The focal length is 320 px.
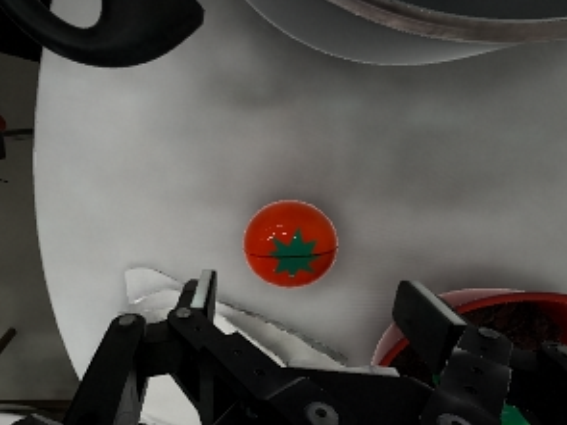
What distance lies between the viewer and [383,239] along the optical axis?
0.829 feet

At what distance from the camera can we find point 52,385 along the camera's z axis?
1.109 meters

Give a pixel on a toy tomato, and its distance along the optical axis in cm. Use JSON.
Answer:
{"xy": [277, 229], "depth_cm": 19.7}

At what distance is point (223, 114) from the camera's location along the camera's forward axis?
21.5 cm

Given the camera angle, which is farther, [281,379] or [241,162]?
[241,162]

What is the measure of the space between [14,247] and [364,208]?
4.002ft

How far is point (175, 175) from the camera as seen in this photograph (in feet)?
0.726

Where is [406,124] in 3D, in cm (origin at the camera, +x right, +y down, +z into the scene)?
(7.3, -5.4, 23.2)

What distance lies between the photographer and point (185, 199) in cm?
22.6

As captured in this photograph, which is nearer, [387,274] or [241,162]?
[241,162]

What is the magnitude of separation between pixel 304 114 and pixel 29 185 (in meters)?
1.073

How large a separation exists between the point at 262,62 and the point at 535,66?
15.7 centimetres

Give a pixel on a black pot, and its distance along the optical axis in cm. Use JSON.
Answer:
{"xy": [131, 31], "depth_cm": 10.2}

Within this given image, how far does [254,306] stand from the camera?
257 millimetres

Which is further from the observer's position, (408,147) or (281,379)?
(408,147)

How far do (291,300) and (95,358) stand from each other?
7.54 inches

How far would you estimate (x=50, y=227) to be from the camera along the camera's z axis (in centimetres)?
21.8

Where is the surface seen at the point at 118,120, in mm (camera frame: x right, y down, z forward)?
(-114, -63, 206)

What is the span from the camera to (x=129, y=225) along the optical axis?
22.6 centimetres
